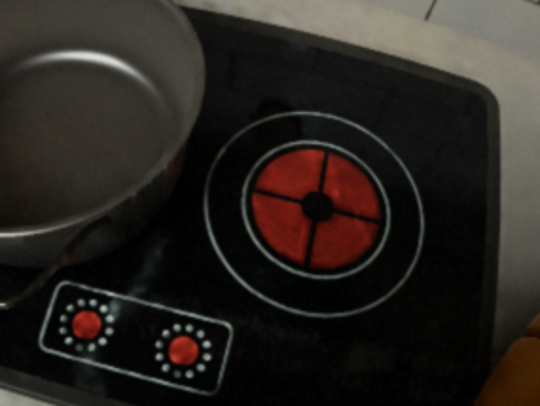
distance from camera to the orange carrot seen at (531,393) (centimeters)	19
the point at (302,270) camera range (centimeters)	23
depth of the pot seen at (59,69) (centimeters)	26
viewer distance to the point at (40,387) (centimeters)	20
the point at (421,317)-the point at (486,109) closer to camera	point at (421,317)
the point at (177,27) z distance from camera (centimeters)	21
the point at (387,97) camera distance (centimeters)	28
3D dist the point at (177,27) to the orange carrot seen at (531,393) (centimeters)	18
